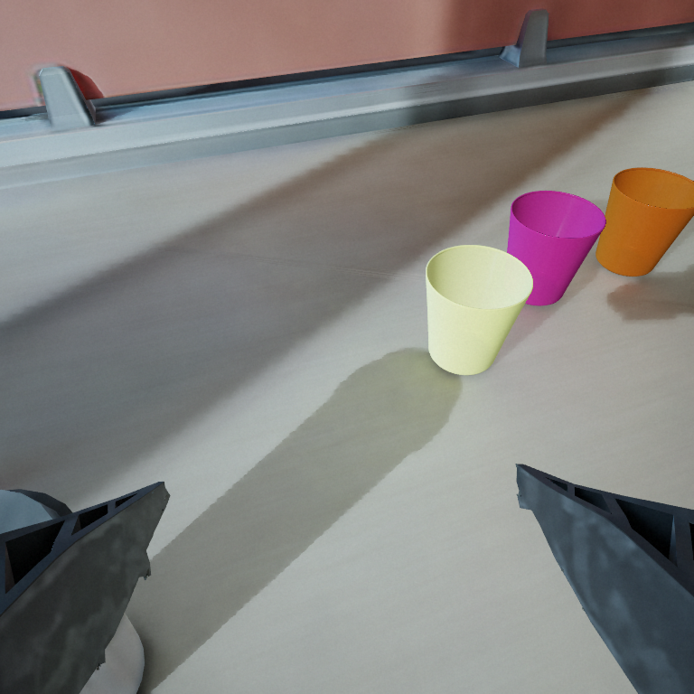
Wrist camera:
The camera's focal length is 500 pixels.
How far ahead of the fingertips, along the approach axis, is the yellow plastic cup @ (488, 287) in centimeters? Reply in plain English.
The approach depth from the fingertips to the yellow plastic cup @ (488, 287) is about 29.2 cm.
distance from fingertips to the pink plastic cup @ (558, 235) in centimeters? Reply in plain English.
The gap from the gripper tips to the pink plastic cup @ (558, 235) is around 42.0 cm.
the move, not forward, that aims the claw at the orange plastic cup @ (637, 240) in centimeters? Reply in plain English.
In the plane perpendicular to the gripper's axis, the tool must move to align with the orange plastic cup @ (637, 240) by 27.2 cm right and 6.6 cm up.
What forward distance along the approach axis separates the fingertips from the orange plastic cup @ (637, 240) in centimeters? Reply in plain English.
Along the gripper's pointing direction, the orange plastic cup @ (637, 240) lies ahead of the fingertips by 34.8 cm.
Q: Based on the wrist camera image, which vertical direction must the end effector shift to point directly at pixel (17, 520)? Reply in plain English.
For the fingers to point right at pixel (17, 520), the wrist-cam view says move down.
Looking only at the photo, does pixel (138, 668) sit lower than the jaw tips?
Yes.
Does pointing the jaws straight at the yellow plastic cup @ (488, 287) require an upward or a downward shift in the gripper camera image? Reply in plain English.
In the camera picture, the jaws need to travel toward the yellow plastic cup @ (488, 287) by going up.
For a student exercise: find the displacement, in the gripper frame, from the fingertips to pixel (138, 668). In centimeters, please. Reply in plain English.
Along the gripper's own axes, pixel (138, 668) is offset from the fingertips by 10.3 cm left, 14.8 cm down and 10.6 cm forward.
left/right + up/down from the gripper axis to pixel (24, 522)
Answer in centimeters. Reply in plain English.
The in-plane displacement from the gripper axis to pixel (24, 522) amounts to 11.5 cm left and 3.7 cm down.
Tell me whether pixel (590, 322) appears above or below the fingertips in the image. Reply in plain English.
Pixel (590, 322) appears above the fingertips in the image.
